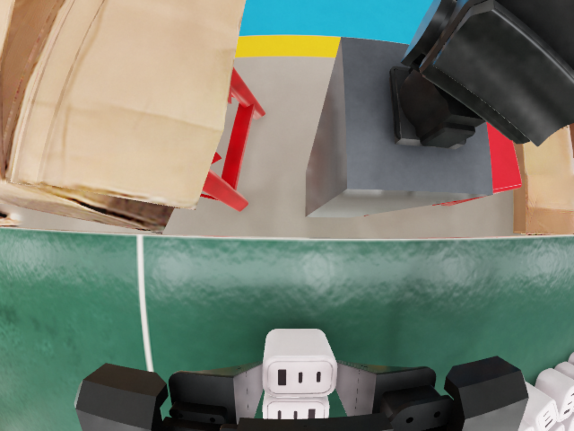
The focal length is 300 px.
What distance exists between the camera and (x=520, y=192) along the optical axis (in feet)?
2.86

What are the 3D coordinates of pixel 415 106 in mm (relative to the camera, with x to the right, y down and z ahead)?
(92, -78, 191)

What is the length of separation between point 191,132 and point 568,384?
0.43m

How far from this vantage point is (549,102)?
0.271 feet

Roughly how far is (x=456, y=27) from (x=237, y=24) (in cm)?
20.3

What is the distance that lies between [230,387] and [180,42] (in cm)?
22.9

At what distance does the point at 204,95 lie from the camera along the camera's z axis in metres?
0.21

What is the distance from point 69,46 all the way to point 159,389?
221 mm

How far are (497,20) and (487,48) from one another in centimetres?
1.6

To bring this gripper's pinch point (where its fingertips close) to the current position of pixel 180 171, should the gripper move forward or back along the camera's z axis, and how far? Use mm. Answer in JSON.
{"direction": "forward", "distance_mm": 37}

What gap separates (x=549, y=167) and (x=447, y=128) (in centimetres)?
85.5

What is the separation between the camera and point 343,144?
0.24m

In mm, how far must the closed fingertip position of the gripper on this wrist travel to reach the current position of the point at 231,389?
80

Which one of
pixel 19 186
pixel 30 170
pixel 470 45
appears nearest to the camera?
pixel 470 45

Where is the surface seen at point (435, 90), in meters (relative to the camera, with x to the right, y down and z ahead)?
(0.093, -0.078, 0.159)

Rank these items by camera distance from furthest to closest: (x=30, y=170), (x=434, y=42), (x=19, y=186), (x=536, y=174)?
(x=536, y=174) > (x=19, y=186) > (x=30, y=170) > (x=434, y=42)

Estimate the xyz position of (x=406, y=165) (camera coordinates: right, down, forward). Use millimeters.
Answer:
(97, -40, 227)

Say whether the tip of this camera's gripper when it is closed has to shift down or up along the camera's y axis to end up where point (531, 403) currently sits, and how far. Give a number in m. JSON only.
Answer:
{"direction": "down", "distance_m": 0.087}

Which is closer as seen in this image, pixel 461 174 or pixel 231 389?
pixel 231 389

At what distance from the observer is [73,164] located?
0.540ft

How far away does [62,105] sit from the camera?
153 mm

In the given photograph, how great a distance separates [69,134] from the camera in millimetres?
160

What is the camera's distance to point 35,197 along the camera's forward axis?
19.3 cm

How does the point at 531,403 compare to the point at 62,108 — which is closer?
the point at 62,108

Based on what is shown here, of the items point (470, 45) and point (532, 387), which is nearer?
point (470, 45)

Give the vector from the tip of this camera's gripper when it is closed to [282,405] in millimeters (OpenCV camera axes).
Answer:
(-12, 27, -6)

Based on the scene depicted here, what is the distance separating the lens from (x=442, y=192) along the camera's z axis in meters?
0.23
